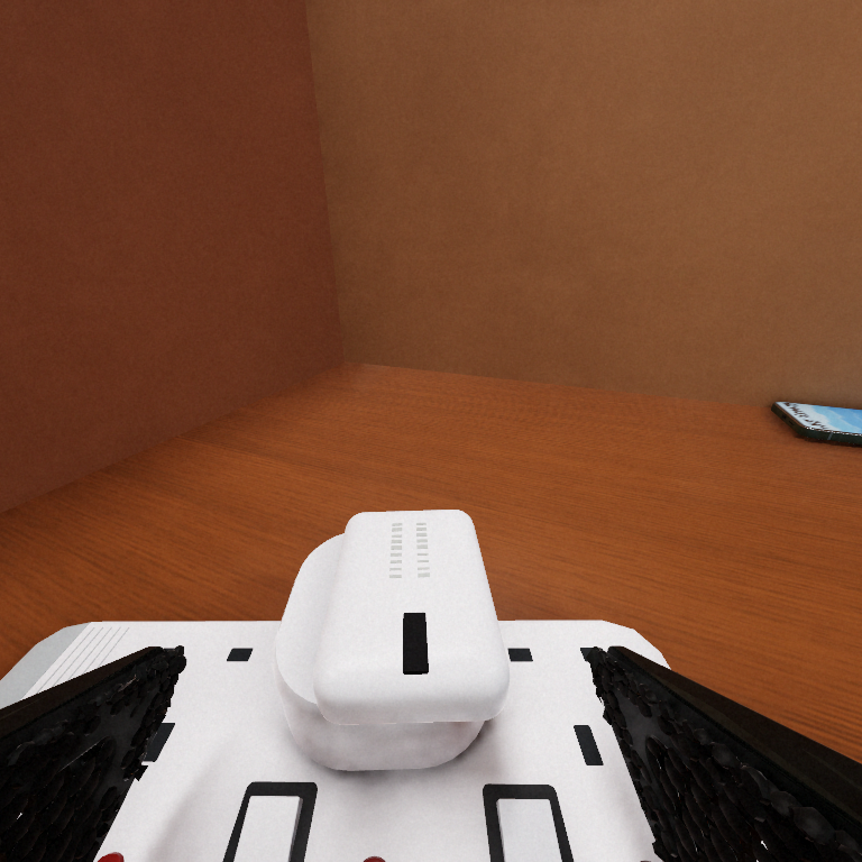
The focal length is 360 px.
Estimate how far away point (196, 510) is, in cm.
22.6
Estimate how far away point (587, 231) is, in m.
0.35
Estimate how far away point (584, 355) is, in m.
0.39
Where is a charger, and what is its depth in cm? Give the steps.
Pixel: (429, 633)
Edges: (272, 671), (496, 615)
Size in pixels = √((496 - 272)² + (671 - 615)²) = 231 px
True size ≈ 5.2 cm
Distance = focal length × true size / size in pixels = 360 × 5.2 / 231 = 8.1 cm
